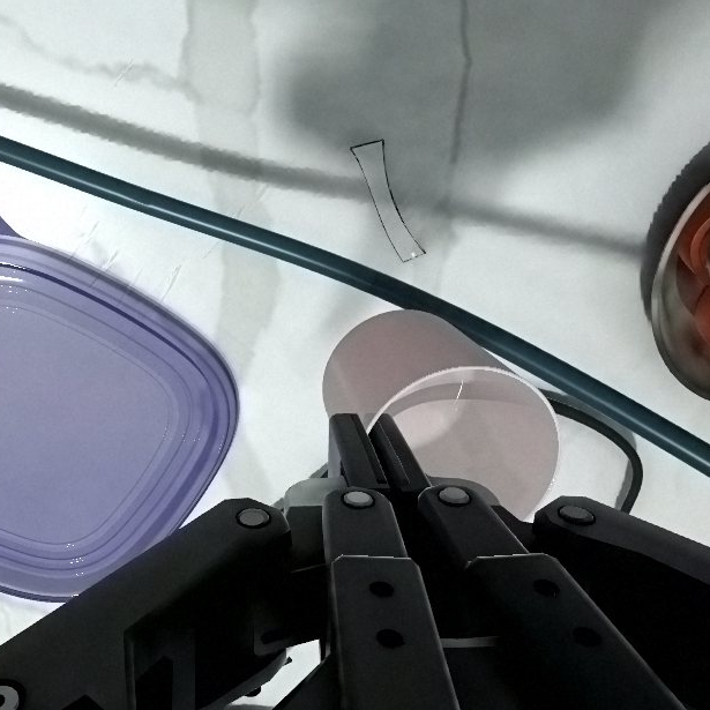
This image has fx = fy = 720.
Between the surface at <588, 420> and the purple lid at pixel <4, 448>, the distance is 28.2 cm.
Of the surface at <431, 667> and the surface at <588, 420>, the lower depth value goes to the surface at <431, 667>.
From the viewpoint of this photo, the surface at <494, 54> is 30.2 cm away.
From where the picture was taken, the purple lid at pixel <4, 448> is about 31.6 cm away.
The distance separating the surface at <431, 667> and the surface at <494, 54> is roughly 27.5 cm.
